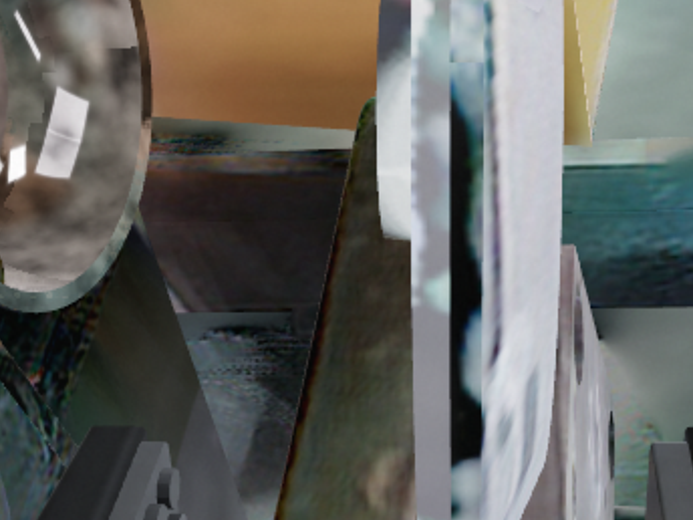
closer to camera (the spot at pixel column 438, row 432 vs the spot at pixel column 79, row 61) - the spot at pixel column 438, row 432
closest to lens, the spot at pixel column 387, row 313 or the spot at pixel column 484, row 454 - the spot at pixel column 484, row 454
the spot at pixel column 333, row 256/the white disc at pixel column 474, row 321 farther from lens - the spot at pixel column 333, row 256
camera range to the spot at pixel column 238, row 1 - 696 millimetres
the spot at pixel column 426, row 67 camera range - 108 millimetres
